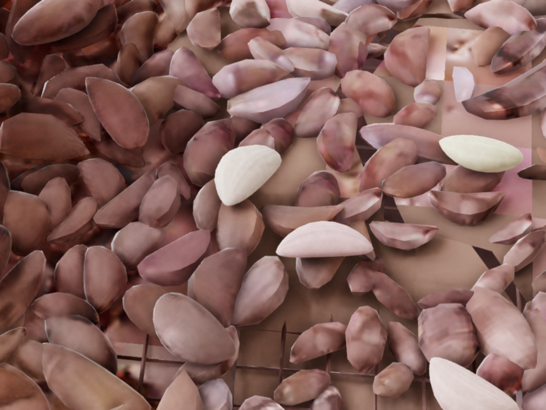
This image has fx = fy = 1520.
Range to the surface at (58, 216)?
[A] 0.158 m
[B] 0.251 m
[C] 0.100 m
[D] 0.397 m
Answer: D
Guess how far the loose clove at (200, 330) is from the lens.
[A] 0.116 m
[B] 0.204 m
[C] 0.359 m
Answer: C
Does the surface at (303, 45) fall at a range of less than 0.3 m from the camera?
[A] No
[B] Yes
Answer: A
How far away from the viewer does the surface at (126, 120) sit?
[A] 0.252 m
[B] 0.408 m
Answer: B
